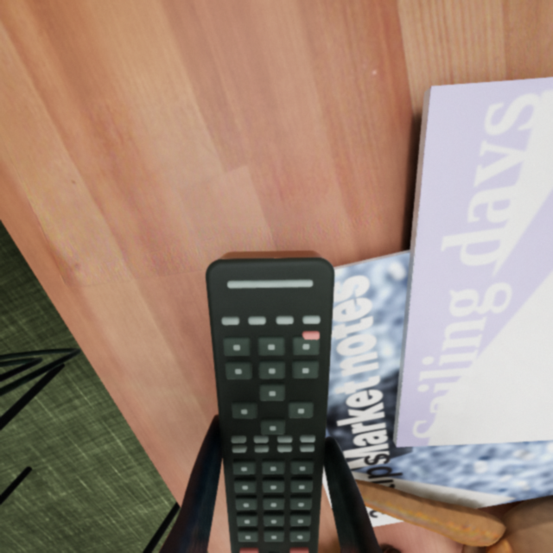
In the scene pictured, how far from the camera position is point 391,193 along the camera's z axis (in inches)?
4.95

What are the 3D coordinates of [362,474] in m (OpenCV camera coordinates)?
(0.061, 0.141, 0.164)

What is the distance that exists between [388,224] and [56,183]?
0.184m

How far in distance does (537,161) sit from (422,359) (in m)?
0.110

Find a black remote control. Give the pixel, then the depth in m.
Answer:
[261,366], 0.082 m

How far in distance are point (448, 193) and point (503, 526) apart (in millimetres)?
229

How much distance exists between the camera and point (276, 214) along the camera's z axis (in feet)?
0.424

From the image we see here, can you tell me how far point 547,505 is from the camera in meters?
0.161

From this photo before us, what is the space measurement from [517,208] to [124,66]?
201 millimetres

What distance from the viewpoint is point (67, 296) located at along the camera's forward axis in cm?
14.4

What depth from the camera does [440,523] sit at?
0.499ft

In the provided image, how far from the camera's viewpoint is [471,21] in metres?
0.106

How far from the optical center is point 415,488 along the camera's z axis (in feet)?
0.549

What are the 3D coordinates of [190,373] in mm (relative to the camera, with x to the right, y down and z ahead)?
(-59, 66, 158)

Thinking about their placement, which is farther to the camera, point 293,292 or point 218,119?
point 218,119

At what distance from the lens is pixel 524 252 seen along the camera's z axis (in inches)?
4.58

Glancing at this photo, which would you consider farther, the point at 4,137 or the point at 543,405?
the point at 543,405
